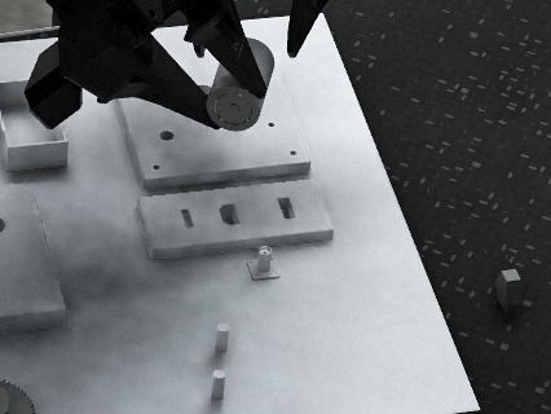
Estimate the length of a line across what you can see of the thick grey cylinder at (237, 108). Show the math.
Actual size ~ 3.5 cm
Edge pixels: (210, 88), (255, 122)
Size in pixels = sqrt((255 - 210)**2 + (122 - 88)**2) = 56 px
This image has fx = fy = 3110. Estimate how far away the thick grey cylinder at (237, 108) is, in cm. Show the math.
Distance = focal length * actual size / size in pixels = 3110 * 3.5 / 56 = 194.4 cm
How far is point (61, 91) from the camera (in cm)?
188.8
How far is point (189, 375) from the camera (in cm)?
186.3
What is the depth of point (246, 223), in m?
1.96
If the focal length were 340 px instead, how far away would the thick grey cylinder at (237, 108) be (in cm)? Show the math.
Distance = focal length * actual size / size in pixels = 340 * 3.5 / 56 = 21.2 cm
